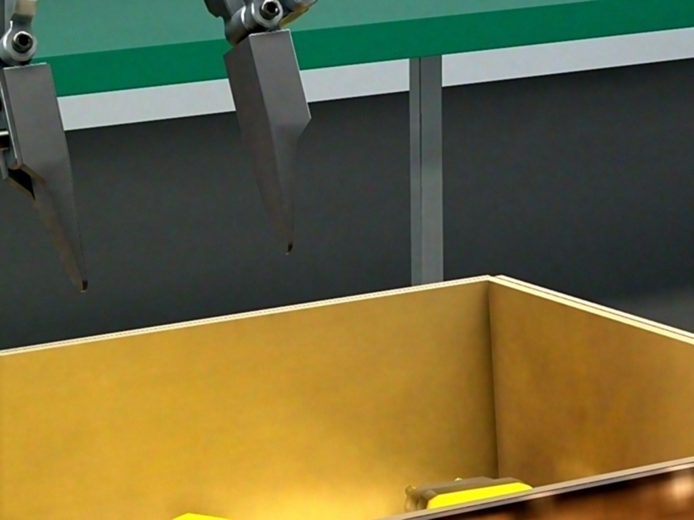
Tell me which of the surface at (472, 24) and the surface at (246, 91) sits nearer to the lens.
It looks like the surface at (246, 91) is nearer.

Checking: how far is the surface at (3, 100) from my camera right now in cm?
About 60.8 cm.

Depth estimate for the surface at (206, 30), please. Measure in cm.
That's 231.3 cm.

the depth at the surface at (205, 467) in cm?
Depth: 78.2 cm.

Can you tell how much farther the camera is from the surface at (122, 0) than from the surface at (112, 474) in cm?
My estimate is 171.3 cm.

